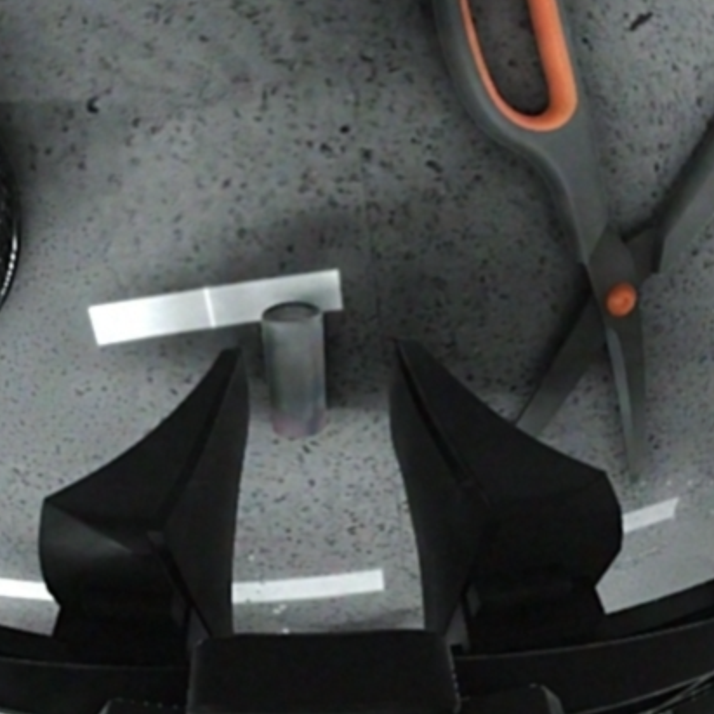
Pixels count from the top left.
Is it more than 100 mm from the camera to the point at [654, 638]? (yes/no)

No.

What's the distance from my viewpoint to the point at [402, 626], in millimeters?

190 mm.

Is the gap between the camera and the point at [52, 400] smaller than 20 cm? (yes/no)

Yes.

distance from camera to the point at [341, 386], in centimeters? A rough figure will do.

14 cm.

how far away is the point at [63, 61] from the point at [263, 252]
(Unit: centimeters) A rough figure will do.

8 cm.

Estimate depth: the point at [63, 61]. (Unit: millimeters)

98 mm.

